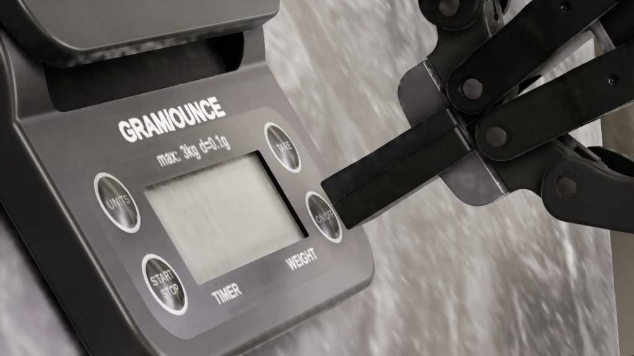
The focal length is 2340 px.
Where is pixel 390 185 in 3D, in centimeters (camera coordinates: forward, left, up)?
(53.7, -1.7, -0.2)

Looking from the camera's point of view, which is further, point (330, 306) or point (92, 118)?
point (330, 306)

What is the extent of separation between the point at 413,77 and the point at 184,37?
5.5 cm

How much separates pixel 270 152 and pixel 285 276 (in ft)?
0.131

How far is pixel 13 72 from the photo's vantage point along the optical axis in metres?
0.462

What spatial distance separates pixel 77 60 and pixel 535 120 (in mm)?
109

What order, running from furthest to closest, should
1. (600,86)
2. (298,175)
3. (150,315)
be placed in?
(298,175), (600,86), (150,315)

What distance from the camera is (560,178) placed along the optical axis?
521 mm

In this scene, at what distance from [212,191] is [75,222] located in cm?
6.7

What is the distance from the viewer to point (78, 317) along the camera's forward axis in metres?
0.462

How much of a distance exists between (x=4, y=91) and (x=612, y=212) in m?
0.141

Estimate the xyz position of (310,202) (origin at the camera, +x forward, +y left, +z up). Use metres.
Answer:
(0.557, 0.002, -0.006)

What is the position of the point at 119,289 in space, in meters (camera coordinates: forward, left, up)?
(0.461, 0.039, -0.022)

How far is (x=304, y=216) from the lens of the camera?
0.551m

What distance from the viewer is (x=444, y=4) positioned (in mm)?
523

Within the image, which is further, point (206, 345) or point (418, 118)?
point (418, 118)

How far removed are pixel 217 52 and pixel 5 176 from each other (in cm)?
11.5

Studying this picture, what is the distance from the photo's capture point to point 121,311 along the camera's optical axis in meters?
0.459

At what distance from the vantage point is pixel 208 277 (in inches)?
19.69

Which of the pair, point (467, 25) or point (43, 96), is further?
point (467, 25)

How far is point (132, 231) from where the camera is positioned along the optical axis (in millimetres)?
477

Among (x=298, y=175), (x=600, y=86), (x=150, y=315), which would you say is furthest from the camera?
(x=298, y=175)

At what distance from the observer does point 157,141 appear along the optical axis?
1.667 feet
